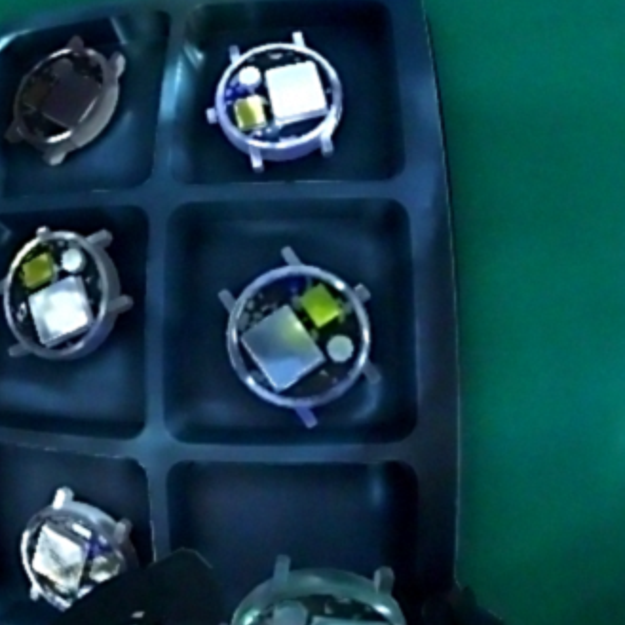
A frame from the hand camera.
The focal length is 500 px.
The Euclidean distance from point (42, 409) to the round casing at (73, 111) measures 3.6 inches.
Point (603, 325) sits 5.4 inches from the camera.
The distance of point (420, 67) from point (217, 57) is about 2.6 inches.
The camera is separated from the round casing at (73, 111) by 5.1 inches.
In this image, the depth of point (225, 166) is roughly 5.5 inches.
